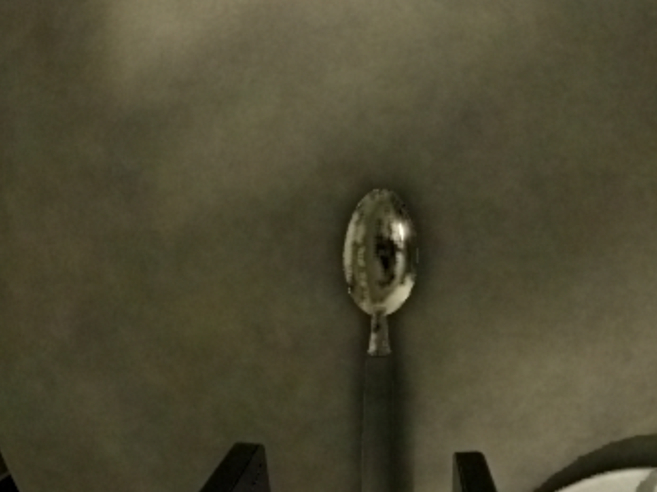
Does pixel (245, 481) lie beyond 0.04 meters of the camera?
[A] Yes
[B] No
[A] Yes
Camera distance of the spoon at (387, 262)?
[A] 0.050 meters
[B] 0.097 meters
[C] 0.189 meters
[D] 0.025 meters
[C] 0.189 meters
Give the depth of pixel (211, 195) relative to the camera.
[A] 0.137 meters
[B] 0.202 meters
[B] 0.202 meters
Can you tell me whether pixel (572, 474) or pixel (67, 195) is closer to the camera?
[A] pixel (572, 474)
[B] pixel (67, 195)
[A] pixel (572, 474)
Guess how far pixel (610, 23) is from the lens.
[A] 0.117 meters
[B] 0.168 meters
[C] 0.082 meters
[B] 0.168 meters
Pixel (389, 475) — depth?
[A] 0.316 meters
[B] 0.185 meters
[B] 0.185 meters
